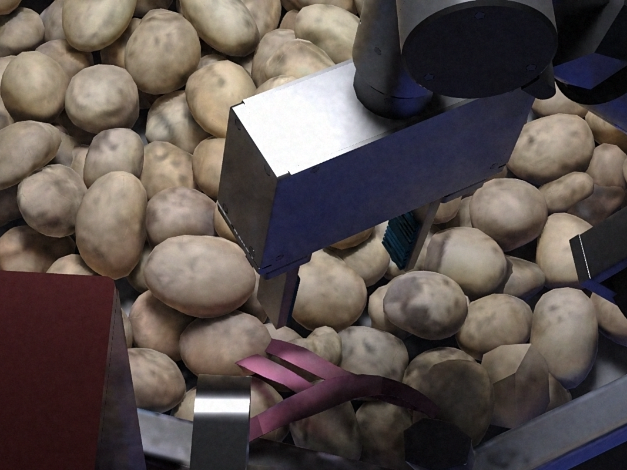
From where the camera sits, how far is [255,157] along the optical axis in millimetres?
647

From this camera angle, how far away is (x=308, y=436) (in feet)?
2.846

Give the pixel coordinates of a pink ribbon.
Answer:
(292, 355)

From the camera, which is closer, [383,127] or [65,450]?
[65,450]

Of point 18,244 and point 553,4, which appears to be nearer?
point 553,4

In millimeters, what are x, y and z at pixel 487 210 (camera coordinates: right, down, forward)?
(108, -15, 920)

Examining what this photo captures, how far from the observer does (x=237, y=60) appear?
0.985m

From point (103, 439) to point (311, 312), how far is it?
49.8 centimetres

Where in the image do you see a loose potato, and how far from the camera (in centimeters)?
(189,267), 86.2 centimeters

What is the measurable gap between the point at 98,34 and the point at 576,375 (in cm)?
36.8

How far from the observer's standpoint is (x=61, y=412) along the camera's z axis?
0.387 meters

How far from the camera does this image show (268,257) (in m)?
0.691

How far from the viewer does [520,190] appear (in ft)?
3.030

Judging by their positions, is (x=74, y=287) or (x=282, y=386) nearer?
(x=74, y=287)

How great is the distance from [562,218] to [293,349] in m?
0.197

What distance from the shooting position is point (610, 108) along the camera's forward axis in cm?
58.2

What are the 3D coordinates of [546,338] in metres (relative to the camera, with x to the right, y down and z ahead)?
(0.140, 0.062, 0.893)

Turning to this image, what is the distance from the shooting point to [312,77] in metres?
0.665

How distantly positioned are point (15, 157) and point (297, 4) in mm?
228
